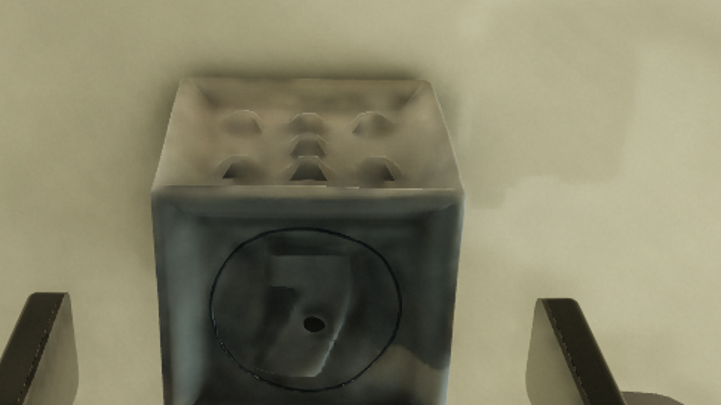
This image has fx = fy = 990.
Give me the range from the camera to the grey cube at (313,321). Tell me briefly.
Depth: 22.8 centimetres.
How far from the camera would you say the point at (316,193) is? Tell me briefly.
Somewhere near 17.2 centimetres.
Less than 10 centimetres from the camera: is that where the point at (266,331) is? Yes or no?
no
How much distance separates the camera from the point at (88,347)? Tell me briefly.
Somewhere near 25.0 centimetres.
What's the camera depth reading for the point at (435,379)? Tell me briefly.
I'd estimate 19.0 centimetres.
